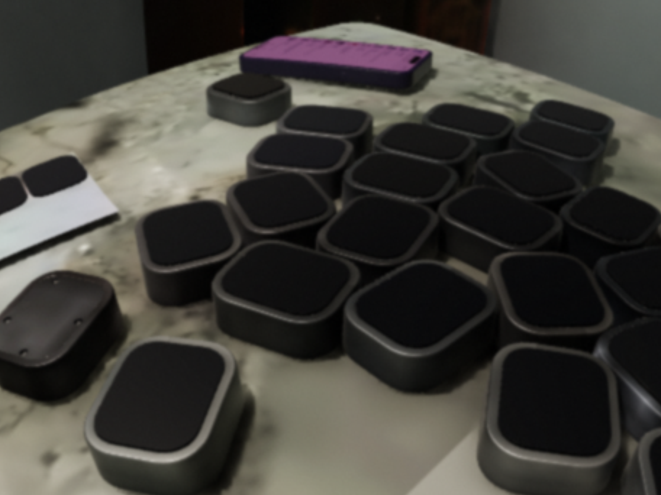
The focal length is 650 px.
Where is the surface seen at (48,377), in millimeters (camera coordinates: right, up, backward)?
(-118, -48, -248)

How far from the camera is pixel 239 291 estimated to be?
0.912 feet

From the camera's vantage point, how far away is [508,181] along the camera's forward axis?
1.184 feet

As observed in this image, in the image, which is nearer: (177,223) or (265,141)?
(177,223)

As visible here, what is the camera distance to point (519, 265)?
0.955 ft

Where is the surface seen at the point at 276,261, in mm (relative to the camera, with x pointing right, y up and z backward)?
(-25, -6, -296)

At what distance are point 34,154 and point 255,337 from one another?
0.949 feet

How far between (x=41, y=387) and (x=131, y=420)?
0.194 ft

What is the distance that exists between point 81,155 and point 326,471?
12.79 inches

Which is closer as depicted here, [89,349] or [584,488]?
[584,488]

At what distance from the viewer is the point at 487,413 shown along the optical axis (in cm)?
21.8

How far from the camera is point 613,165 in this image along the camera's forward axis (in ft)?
1.43

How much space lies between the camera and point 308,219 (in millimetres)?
328

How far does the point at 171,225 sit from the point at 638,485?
245mm

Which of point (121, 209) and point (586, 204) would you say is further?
point (121, 209)

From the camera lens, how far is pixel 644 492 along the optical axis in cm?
18.5

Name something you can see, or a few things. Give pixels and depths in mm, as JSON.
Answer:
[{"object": "black-topped case", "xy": [257, 293], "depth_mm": 277}]

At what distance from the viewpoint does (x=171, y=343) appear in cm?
25.2
